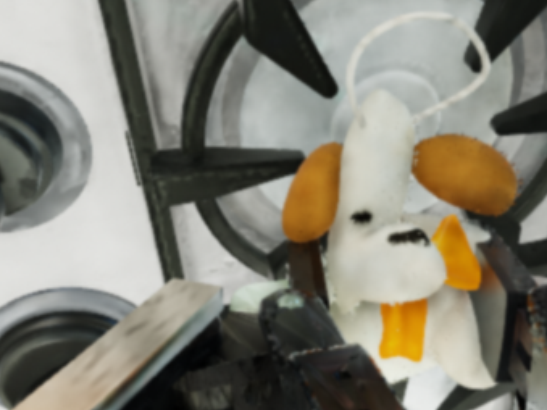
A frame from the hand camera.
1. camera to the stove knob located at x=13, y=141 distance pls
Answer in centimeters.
The camera is 16.5 centimeters from the stove knob located at x=13, y=141.
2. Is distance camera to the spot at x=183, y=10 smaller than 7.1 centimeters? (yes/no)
No
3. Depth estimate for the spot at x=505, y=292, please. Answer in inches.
Close to 5.3 inches.
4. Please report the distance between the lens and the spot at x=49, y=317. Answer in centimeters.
Estimated at 21.1 centimeters.
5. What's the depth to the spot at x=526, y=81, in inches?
Around 8.0 inches.
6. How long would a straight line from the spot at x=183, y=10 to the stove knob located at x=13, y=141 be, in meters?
Estimated: 0.051 meters.
